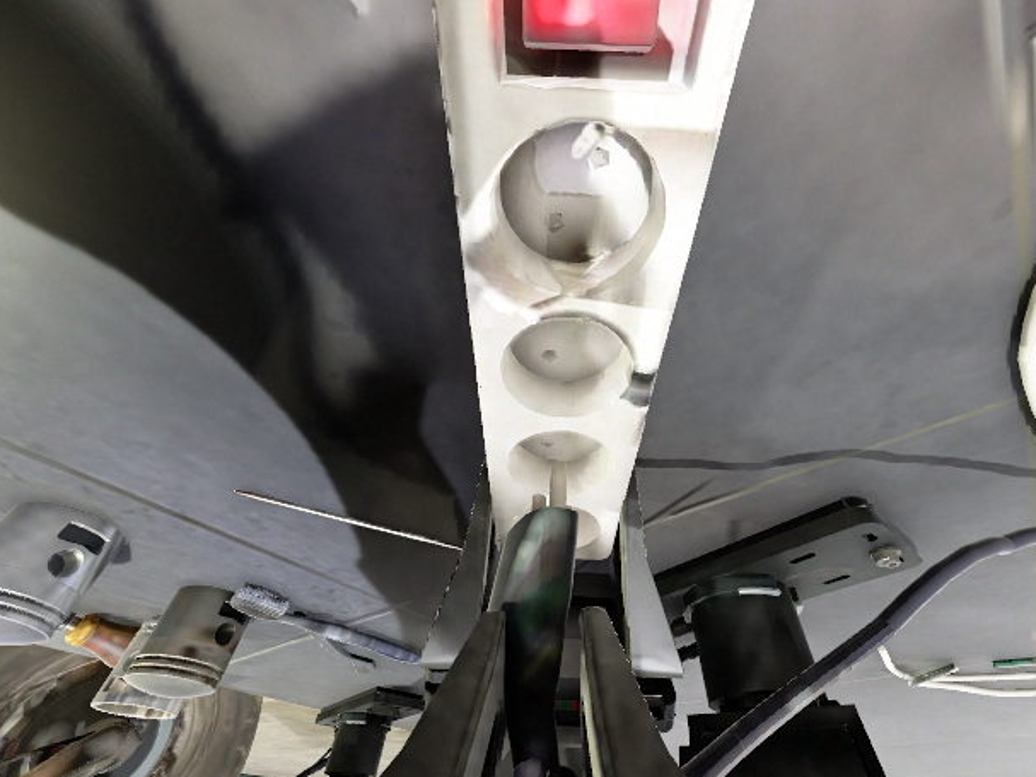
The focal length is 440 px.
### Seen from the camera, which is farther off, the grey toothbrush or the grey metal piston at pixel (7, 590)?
the grey toothbrush

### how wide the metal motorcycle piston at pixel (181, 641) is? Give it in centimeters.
5.9 cm

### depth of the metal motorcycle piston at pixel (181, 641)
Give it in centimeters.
31.2 cm

